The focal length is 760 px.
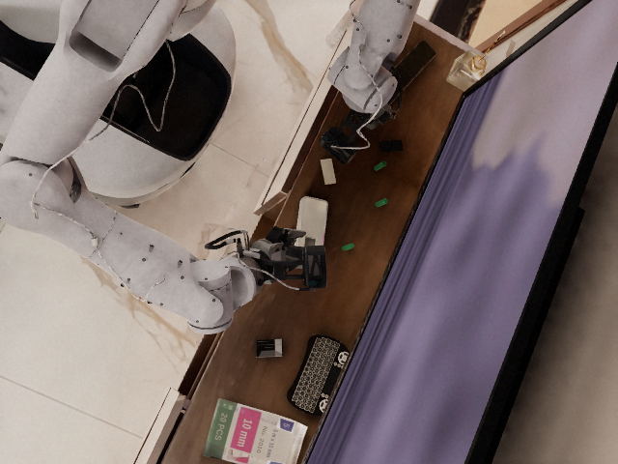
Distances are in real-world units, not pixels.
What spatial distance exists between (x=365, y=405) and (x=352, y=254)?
45.2 cm

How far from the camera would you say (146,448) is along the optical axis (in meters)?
1.441

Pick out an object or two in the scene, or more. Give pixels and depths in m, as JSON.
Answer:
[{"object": "black remote control", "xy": [413, 62], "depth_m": 1.575}, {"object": "flat screen tv", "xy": [483, 282], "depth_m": 0.904}, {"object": "flat printed rectangle", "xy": [229, 441], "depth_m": 1.379}]

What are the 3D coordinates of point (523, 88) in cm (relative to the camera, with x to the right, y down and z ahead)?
(31.4, -21.0, 111.2)

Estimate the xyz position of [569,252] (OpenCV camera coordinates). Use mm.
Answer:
(328, 26, 958)

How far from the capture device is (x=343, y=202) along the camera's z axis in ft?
4.948

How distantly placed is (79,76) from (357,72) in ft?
1.514

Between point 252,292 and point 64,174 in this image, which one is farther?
point 252,292

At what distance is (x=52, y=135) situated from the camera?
98.0 centimetres

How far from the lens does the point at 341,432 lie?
1.141 m

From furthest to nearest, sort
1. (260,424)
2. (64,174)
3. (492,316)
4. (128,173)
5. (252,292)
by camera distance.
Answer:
1. (128,173)
2. (260,424)
3. (252,292)
4. (64,174)
5. (492,316)

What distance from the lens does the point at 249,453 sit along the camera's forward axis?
54.59 inches

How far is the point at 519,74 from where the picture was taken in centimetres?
116.5

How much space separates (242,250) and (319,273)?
0.424 feet

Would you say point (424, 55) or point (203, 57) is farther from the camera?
point (203, 57)

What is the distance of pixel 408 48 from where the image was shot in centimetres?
159.7

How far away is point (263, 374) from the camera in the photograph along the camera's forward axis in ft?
4.646

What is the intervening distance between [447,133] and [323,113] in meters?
0.268
